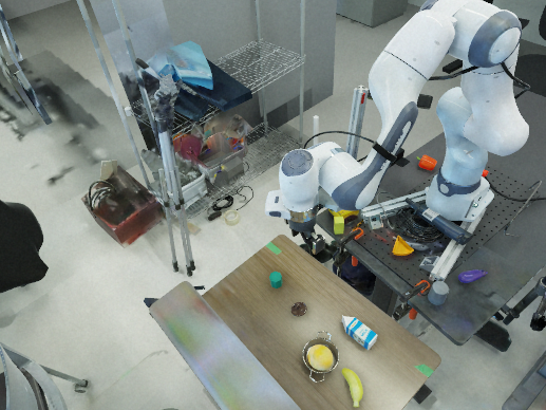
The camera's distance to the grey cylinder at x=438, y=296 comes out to forty-five inches.
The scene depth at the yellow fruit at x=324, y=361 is forty-one inches.
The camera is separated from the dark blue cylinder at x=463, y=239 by forty-eight inches.
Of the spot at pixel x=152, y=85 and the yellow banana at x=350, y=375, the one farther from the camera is the spot at pixel x=152, y=85.
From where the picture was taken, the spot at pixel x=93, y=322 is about seventy-eight inches away.
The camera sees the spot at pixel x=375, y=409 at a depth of forty inches.
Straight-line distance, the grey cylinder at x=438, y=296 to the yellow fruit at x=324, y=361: fifteen inches.
